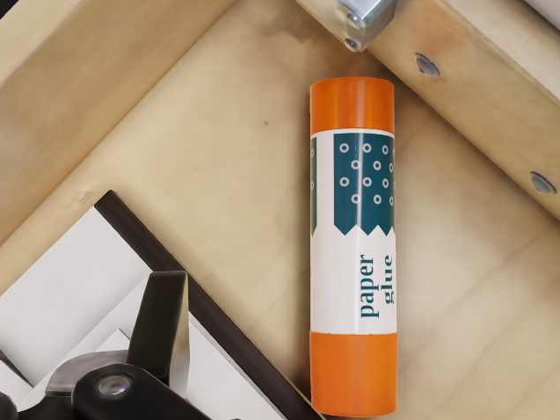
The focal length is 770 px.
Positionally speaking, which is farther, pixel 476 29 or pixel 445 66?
pixel 445 66

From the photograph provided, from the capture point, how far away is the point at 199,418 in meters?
0.101

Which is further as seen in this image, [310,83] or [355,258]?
[310,83]

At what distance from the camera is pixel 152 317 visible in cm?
13.3

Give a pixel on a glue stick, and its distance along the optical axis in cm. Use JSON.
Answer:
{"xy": [352, 155], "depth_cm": 23.6}

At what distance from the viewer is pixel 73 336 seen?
0.838ft

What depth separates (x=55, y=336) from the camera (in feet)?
0.839

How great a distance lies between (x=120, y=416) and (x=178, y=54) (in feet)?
0.599

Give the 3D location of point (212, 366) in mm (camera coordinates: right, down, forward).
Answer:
(-22, 50, 248)

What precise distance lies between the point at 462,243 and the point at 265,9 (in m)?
0.105

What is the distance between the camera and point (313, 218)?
24.3 centimetres

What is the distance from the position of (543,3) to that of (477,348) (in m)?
0.122

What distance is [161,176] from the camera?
26.7 centimetres

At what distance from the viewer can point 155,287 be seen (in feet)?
0.472

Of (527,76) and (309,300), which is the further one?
(309,300)

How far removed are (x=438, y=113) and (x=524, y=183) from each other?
36 millimetres

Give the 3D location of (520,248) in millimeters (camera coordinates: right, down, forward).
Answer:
(79, 13, 258)

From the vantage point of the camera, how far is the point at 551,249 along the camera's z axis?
257 millimetres
